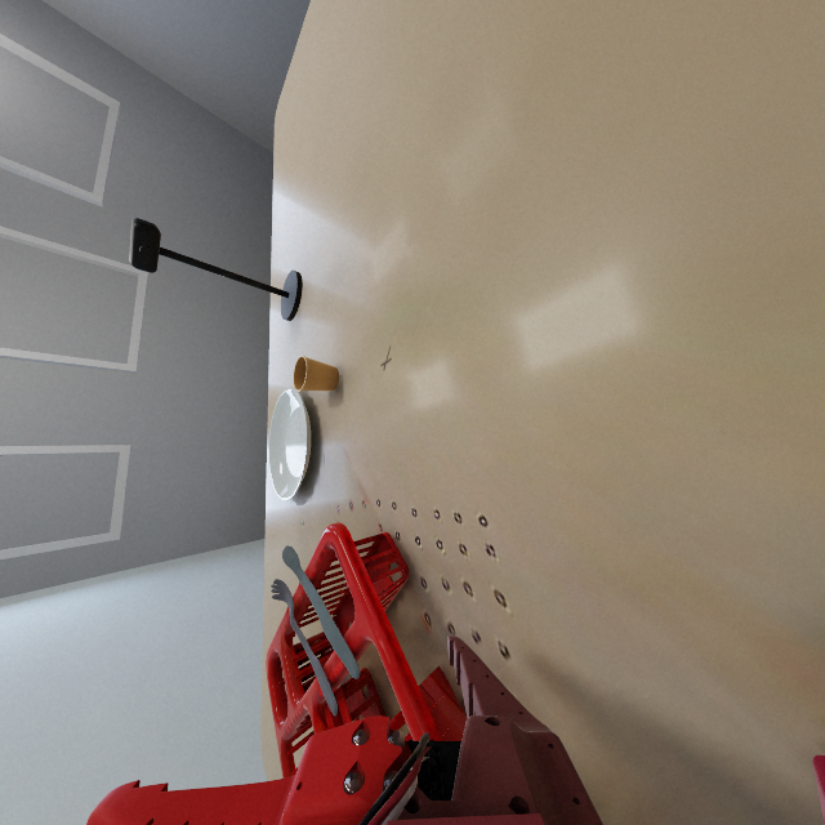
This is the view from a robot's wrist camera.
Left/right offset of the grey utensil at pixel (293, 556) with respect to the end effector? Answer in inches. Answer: left: 5.2
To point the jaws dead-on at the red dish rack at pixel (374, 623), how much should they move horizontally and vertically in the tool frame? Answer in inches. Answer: left: 1.3 / down: 0.6
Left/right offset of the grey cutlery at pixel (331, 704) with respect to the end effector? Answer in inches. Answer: left: 2.7
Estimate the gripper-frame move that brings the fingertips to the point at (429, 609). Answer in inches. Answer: right: 0.4 / down: 1.3 / forward: 3.6
